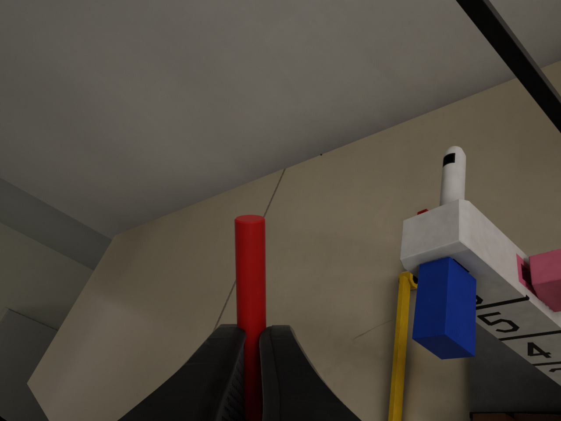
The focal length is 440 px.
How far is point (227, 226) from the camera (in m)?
1.025
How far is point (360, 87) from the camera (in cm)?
66.7
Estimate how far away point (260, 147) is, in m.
0.921
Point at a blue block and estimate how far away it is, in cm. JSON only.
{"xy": [439, 320], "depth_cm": 13.4}
